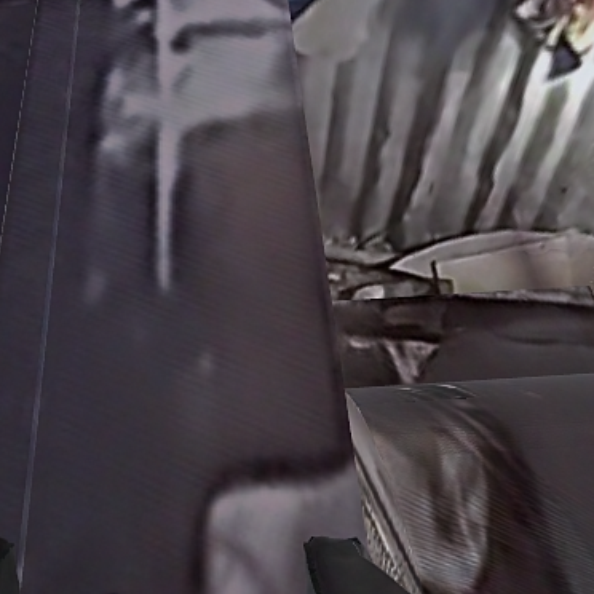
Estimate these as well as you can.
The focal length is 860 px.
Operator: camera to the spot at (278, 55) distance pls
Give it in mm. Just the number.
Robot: 198
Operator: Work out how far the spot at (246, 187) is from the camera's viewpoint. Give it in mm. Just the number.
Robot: 170
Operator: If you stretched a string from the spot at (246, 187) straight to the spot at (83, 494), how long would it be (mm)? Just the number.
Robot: 71
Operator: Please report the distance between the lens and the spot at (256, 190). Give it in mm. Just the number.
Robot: 170
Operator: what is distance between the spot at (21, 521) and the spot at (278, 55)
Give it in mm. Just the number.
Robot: 122
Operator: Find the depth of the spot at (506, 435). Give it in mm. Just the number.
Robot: 291
